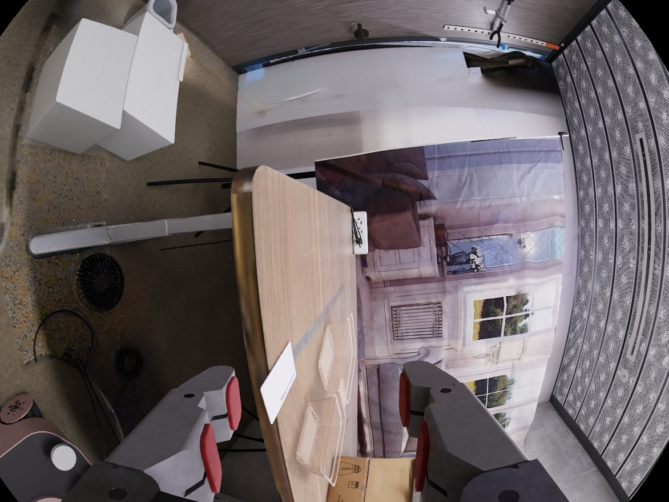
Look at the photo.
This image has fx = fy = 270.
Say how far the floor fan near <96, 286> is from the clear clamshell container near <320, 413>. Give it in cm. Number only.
83.4
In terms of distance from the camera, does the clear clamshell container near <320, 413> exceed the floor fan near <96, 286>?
No.
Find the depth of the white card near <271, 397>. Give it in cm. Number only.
23.7
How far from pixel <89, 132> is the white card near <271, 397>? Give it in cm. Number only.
86.0
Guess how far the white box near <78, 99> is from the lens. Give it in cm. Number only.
38.1
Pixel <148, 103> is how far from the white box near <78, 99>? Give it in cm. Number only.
27.4
